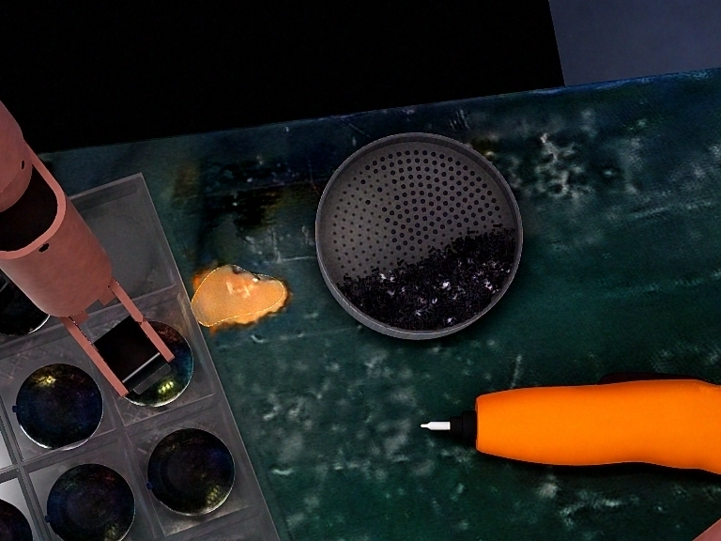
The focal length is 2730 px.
the round perforated dish located at (429, 191) - width:
0.11 m.
the round perforated dish located at (429, 191) → the orange screwdriver located at (544, 433) length:
0.15 m.
